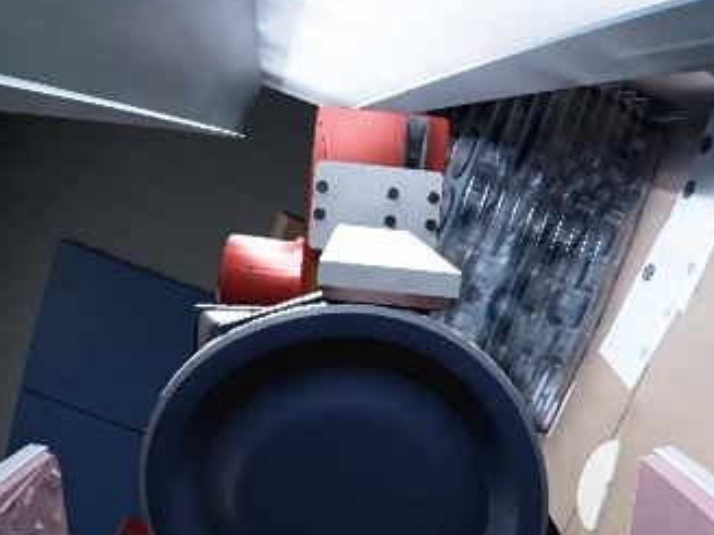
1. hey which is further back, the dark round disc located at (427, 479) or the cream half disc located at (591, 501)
The cream half disc.
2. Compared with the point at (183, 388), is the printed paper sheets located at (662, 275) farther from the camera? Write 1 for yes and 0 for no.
1
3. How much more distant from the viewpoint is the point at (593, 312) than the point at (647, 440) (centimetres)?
16.5 cm.
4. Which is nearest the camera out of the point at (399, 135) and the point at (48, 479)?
The point at (48, 479).
